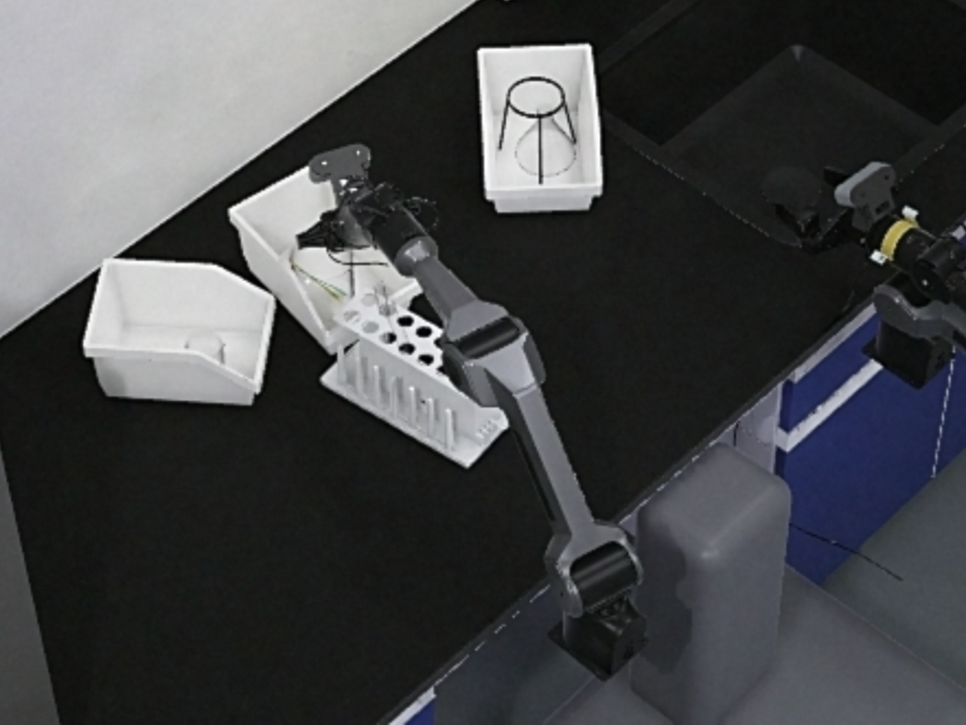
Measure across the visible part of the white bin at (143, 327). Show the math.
True size: about 23.4 cm
Edges: (87, 325), (268, 337)
Size in pixels = sqrt((268 - 87)^2 + (337 - 325)^2) = 181 px
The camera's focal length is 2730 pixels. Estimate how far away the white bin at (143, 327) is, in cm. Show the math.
Depth = focal length * true size / size in pixels = 2730 * 23.4 / 181 = 352.9 cm
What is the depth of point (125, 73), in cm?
353.7
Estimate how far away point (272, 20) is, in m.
3.713
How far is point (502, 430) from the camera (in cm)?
347.5
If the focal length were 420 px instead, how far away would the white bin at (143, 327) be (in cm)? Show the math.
Depth = focal length * true size / size in pixels = 420 * 23.4 / 181 = 54.3 cm
